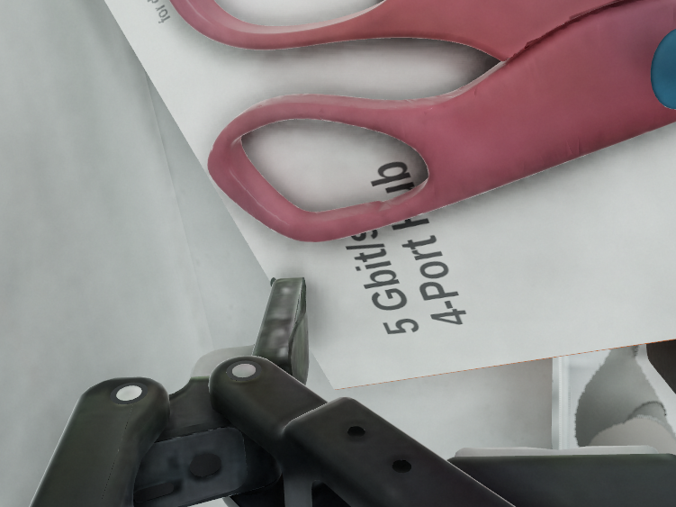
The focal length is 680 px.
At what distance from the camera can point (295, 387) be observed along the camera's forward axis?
11.1 cm

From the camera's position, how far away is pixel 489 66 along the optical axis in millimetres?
118

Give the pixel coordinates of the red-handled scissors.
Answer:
(522, 2)

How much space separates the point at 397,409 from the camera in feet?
0.745

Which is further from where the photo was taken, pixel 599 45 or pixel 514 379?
pixel 514 379

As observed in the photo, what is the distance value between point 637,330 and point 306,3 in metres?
0.090

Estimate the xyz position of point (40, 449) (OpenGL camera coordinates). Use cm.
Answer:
(-5.9, -3.9, -13.6)

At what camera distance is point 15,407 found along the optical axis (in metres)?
0.129

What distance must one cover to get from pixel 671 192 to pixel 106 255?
12.4 centimetres

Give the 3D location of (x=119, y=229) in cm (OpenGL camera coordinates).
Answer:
(-5.6, 0.6, -17.2)

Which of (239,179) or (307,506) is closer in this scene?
(307,506)

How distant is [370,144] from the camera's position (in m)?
0.134

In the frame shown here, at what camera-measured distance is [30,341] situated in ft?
0.442

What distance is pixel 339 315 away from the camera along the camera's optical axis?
0.526 feet

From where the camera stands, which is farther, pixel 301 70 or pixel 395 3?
pixel 301 70

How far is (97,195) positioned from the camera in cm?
16.3

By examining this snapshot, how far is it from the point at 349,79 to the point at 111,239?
0.252 ft
